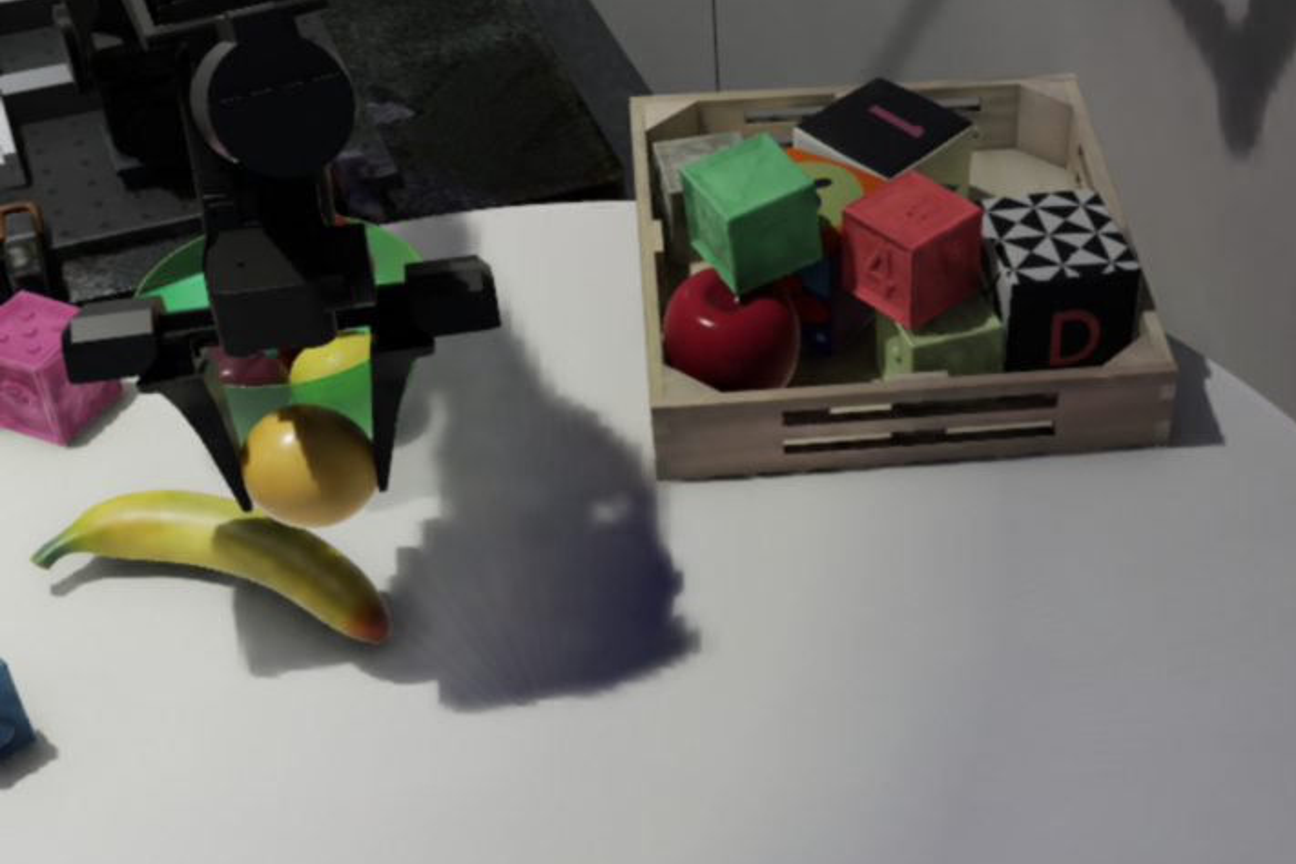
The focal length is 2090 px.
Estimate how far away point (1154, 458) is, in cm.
114.3
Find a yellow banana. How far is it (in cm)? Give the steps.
Location: (303, 580)
Edges: (74, 519), (375, 587)
Apparent size = sqrt((375 - 74)^2 + (587 - 519)^2) = 309 px
Physical size ≈ 15.9 cm
Distance = focal length * physical size / apparent size = 2090 * 15.9 / 309 = 107.5 cm
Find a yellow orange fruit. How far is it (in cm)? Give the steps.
Location: (330, 451)
Edges: (242, 472), (373, 459)
Apparent size = sqrt((373 - 242)^2 + (472 - 459)^2) = 132 px
Physical size ≈ 5.8 cm
Distance = focal length * physical size / apparent size = 2090 * 5.8 / 132 = 91.8 cm
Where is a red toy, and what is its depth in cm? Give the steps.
Location: (912, 261)
Edges: (912, 169), (912, 329)
Apparent size = 329 - 169 = 160 px
Physical size ≈ 9.1 cm
Distance = focal length * physical size / apparent size = 2090 * 9.1 / 160 = 118.9 cm
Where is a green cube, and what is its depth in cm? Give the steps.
Location: (773, 221)
Edges: (725, 148), (780, 276)
Apparent size = sqrt((780 - 725)^2 + (276 - 148)^2) = 139 px
Physical size ≈ 7.4 cm
Distance = focal length * physical size / apparent size = 2090 * 7.4 / 139 = 111.3 cm
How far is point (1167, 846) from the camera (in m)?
0.953
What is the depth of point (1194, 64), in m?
1.737
